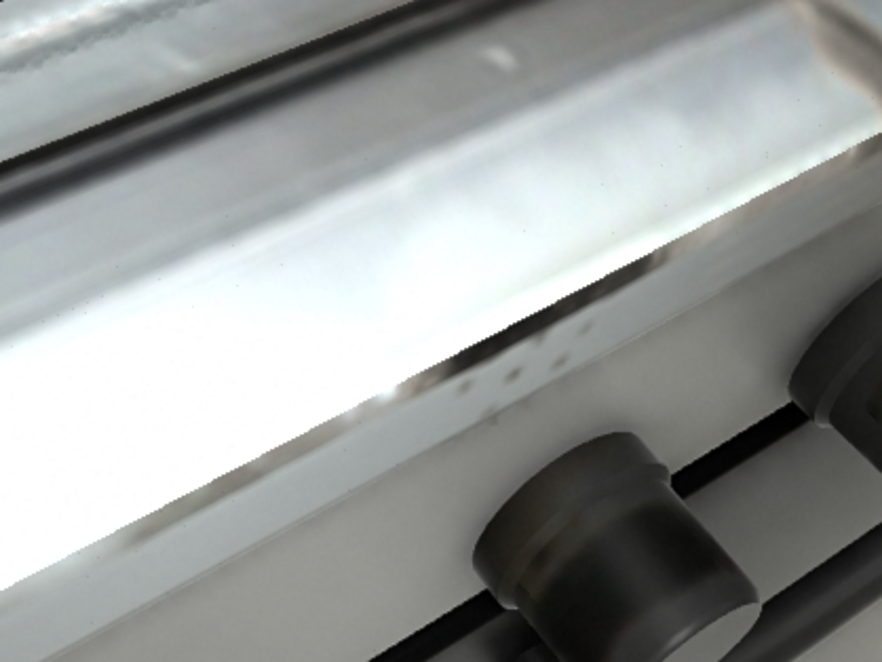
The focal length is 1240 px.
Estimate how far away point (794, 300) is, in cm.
22.5
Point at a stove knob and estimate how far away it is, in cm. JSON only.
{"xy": [610, 509], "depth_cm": 20.7}
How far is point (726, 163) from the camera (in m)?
0.163
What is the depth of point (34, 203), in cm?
13.7
